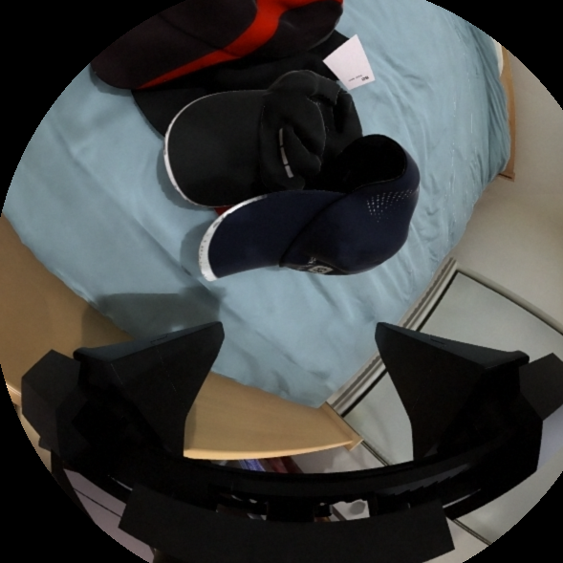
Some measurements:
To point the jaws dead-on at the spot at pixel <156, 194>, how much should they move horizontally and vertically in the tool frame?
left: 14.9 cm, then up: 9.0 cm
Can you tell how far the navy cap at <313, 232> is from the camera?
approximately 15.6 cm
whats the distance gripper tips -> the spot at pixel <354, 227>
approximately 8.0 cm
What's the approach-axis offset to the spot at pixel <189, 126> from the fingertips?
approximately 6.5 cm
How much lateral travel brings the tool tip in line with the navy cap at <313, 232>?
right: 1.0 cm
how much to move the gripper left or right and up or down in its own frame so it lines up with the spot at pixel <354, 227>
right: 3.7 cm, then up: 4.9 cm
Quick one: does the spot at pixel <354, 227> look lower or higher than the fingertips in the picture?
higher
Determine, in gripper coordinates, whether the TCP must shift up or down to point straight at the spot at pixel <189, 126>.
up
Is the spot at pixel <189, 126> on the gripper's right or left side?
left
